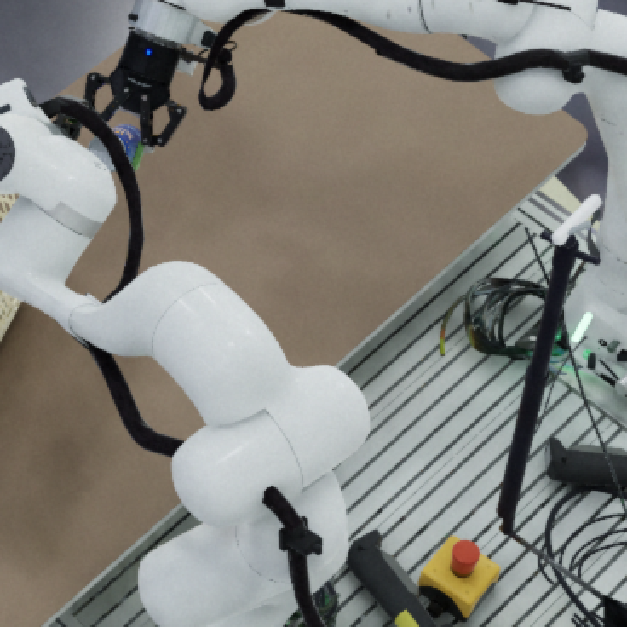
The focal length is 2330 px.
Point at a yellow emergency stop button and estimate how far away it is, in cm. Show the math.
Position in the image: (454, 563)
Endpoints: (429, 560), (480, 603)
Apparent size = √((480 − 429)² + (603 − 560)²) = 67 px
True size ≈ 8.7 cm
Depth = focal length × true size ÷ apparent size = 2330 × 8.7 ÷ 67 = 302.6 cm
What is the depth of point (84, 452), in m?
3.074
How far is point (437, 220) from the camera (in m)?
3.318
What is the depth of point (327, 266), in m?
3.264
